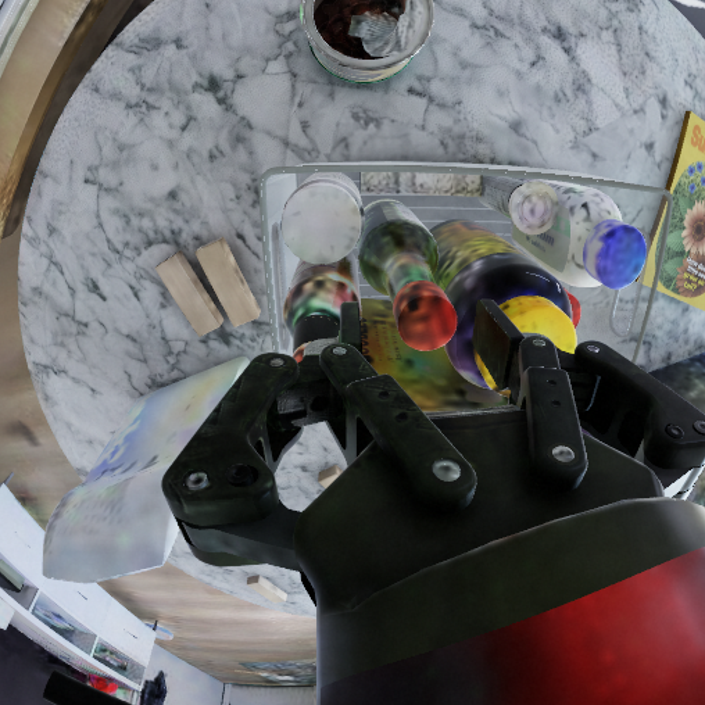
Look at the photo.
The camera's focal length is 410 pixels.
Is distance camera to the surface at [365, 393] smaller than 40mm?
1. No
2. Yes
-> 1
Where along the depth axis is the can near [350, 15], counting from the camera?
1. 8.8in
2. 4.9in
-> 1
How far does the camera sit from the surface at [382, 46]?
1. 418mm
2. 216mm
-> 2
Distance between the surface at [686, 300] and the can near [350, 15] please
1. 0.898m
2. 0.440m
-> 2
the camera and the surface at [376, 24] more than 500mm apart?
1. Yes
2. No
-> 2
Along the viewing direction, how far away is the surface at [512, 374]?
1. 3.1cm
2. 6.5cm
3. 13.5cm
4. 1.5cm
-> 3
